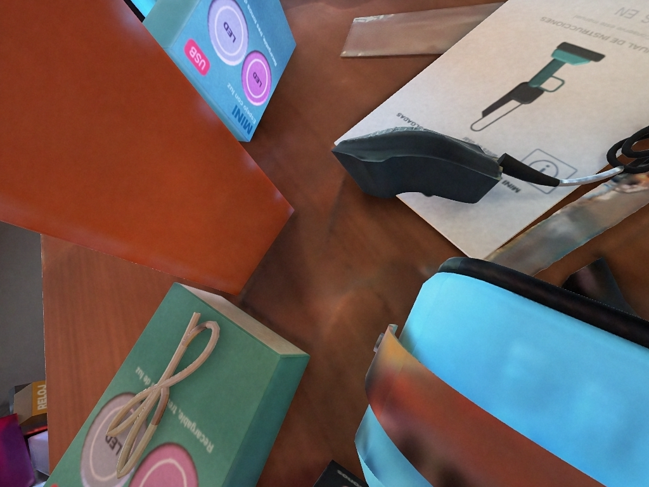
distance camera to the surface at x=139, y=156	10.2 cm
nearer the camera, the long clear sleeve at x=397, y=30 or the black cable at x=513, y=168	The black cable
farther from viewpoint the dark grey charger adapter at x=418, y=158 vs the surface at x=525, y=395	The dark grey charger adapter at x=418, y=158
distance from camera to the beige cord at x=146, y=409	12.5 cm
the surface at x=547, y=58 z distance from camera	18.0 cm
